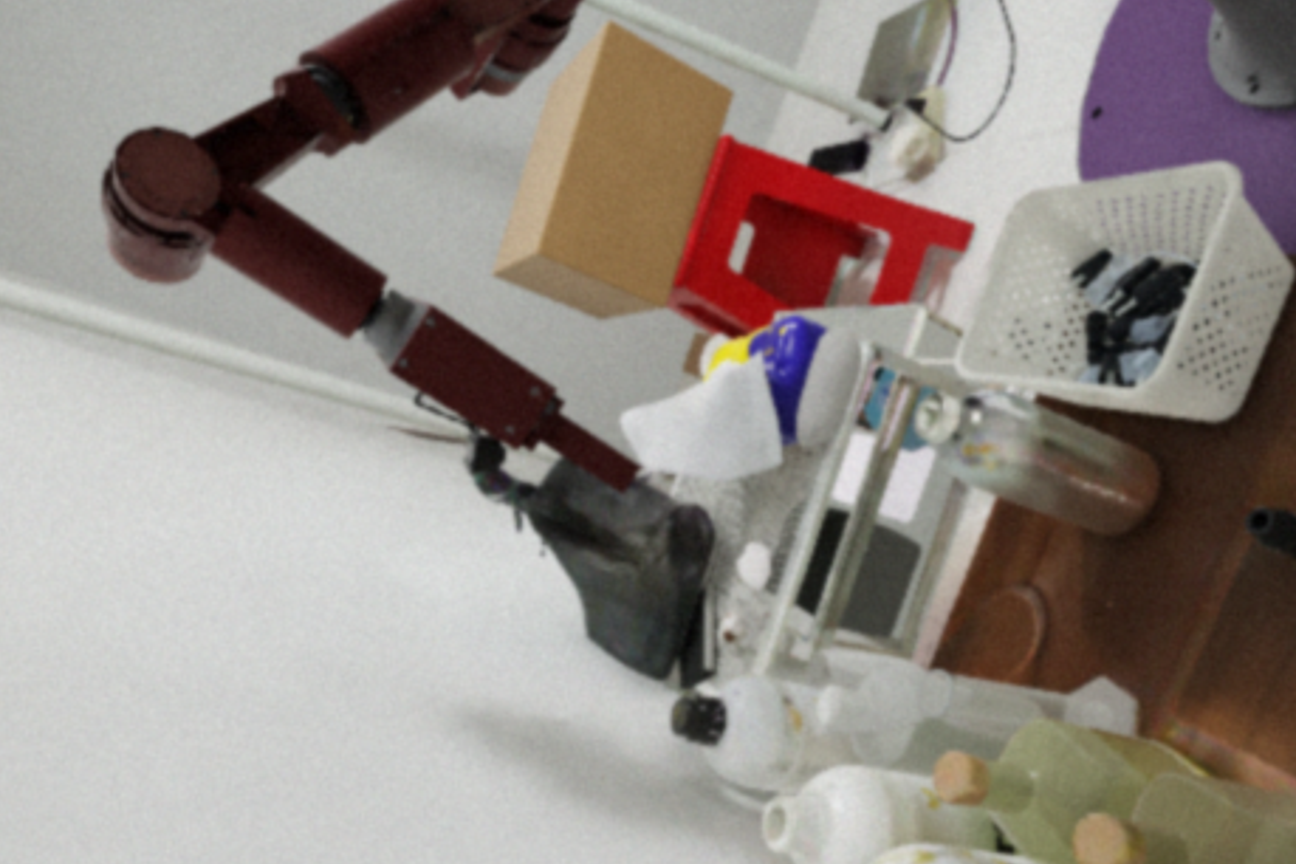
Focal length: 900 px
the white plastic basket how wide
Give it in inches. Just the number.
8.2
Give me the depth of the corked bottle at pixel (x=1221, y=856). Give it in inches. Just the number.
16.4
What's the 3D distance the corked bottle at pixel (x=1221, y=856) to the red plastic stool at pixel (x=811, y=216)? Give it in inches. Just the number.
62.9
